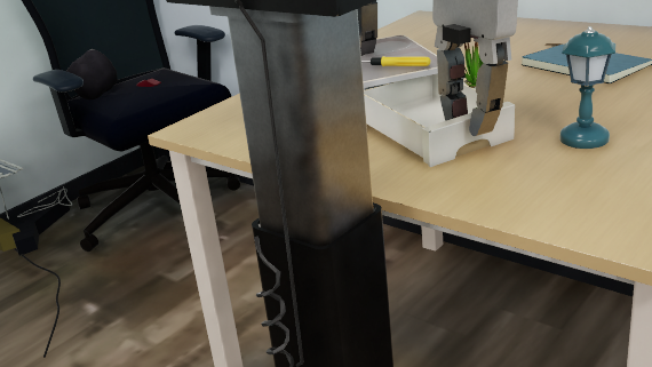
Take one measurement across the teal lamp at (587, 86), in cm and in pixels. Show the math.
Physical span ~ 19.6 cm
Edges: (585, 148), (589, 26)
Span in the image = sqrt((589 - 585)**2 + (148 - 26)**2) = 122 px
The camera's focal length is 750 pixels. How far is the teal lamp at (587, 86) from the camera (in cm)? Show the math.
Depth = focal length * physical span / span in the image = 750 * 19.6 / 122 = 120.5 cm
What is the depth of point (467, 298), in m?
2.15
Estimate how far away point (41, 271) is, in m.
2.60
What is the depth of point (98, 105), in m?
2.61
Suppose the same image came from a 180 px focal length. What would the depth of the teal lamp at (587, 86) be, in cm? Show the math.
Depth = focal length * physical span / span in the image = 180 * 19.6 / 122 = 28.9 cm
